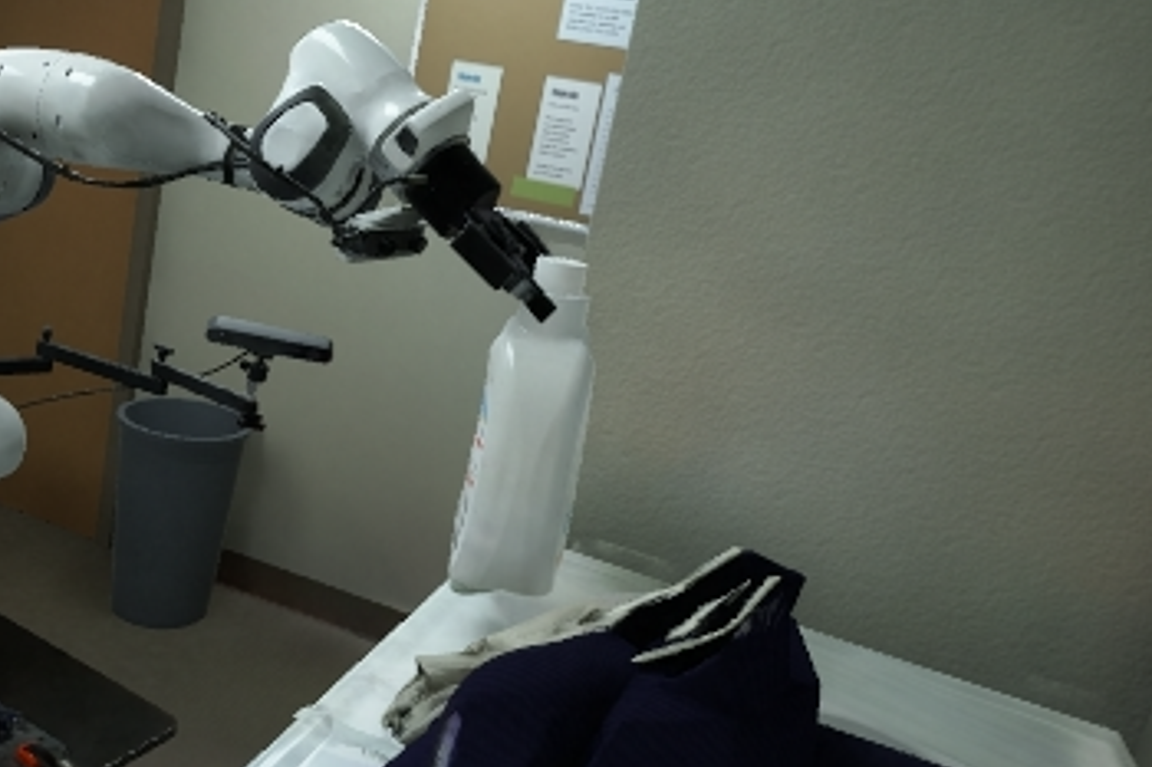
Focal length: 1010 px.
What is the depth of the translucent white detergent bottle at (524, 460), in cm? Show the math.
Real span ≈ 26.5 cm
Opposite edges: (499, 588), (558, 293)
Span in pixels = √((558 - 499)² + (588 - 293)²) = 301 px
Depth = focal length · real span / span in pixels = 1010 · 26.5 / 301 = 88.9 cm
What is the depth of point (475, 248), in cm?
86.2
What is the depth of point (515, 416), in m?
0.855
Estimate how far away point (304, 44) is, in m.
0.939
